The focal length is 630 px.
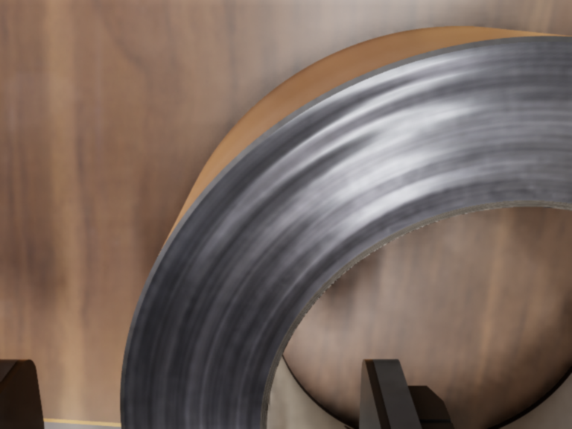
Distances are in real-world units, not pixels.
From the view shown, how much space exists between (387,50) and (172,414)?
0.07 metres

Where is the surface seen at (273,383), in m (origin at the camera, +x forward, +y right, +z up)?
(0.141, -0.003, -0.038)

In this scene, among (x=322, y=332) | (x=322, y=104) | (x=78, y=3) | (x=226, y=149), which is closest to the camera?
(x=322, y=104)

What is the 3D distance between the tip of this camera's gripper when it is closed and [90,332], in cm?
5.1

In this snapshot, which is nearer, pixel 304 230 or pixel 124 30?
pixel 304 230

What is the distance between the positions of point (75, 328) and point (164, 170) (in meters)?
0.05

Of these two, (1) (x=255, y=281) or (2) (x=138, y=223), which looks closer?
(1) (x=255, y=281)

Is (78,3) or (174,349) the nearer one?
(174,349)

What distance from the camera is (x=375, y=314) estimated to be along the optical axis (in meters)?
0.16

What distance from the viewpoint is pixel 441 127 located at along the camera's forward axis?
0.314ft

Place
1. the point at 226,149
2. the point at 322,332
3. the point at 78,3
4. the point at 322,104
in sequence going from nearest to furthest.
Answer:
1. the point at 322,104
2. the point at 226,149
3. the point at 78,3
4. the point at 322,332

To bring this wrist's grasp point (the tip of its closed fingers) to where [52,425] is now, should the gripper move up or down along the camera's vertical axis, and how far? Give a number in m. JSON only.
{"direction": "down", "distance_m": 0.021}

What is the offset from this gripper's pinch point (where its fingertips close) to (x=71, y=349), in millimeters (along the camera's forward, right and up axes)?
(39, -39, 2)

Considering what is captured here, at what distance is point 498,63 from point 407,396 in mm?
58

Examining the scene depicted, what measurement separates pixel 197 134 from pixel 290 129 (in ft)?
0.19

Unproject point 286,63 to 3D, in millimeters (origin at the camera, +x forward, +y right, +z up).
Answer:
(144, 0, 34)

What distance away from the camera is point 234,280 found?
104 mm

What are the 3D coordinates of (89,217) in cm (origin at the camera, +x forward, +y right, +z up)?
(15.5, -4.8, -0.1)

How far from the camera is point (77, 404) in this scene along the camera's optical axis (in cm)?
17.2

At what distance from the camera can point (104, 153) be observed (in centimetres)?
15.0

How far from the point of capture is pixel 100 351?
0.17 meters

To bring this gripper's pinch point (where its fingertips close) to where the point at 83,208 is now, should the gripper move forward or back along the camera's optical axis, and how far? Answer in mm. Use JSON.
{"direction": "forward", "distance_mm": 27}

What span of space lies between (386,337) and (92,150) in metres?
0.09

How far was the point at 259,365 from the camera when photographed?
10.9 cm

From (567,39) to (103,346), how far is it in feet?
0.43

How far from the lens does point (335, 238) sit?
101 mm

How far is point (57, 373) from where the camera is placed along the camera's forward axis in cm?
16.9
